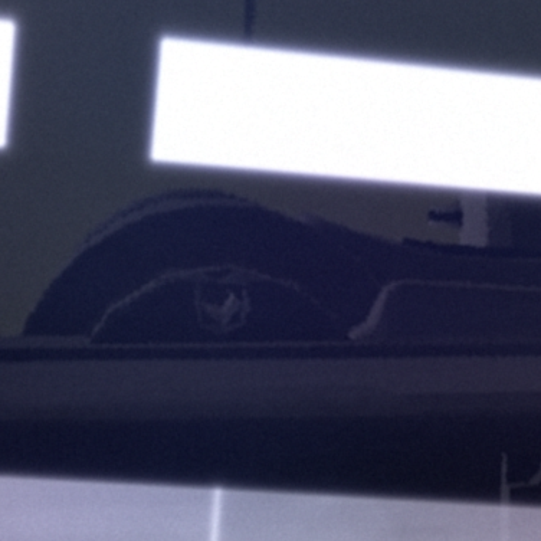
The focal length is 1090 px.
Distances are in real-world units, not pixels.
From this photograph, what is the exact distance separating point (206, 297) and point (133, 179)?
0.014m

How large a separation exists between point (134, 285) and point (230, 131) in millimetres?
19

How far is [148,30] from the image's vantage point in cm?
11.0

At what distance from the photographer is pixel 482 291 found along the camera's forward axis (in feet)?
0.376

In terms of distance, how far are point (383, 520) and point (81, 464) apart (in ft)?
0.106

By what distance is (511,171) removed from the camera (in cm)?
11.4

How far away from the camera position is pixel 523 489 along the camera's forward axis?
0.117m

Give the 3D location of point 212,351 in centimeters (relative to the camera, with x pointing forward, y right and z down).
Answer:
(11.3, -0.6, 0.8)

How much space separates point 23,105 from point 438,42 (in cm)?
4.3

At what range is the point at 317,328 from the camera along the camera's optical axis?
11.4 centimetres

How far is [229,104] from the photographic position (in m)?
0.111

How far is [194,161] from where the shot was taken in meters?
0.111

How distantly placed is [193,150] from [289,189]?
1.1 centimetres

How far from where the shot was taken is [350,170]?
11.3 centimetres

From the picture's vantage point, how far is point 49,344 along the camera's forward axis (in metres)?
0.111

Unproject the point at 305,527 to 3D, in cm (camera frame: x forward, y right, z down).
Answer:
(11.5, 0.4, 2.7)

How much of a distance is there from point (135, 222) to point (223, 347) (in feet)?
0.052

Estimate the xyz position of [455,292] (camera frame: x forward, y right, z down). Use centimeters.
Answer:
(11.4, 1.9, 0.2)
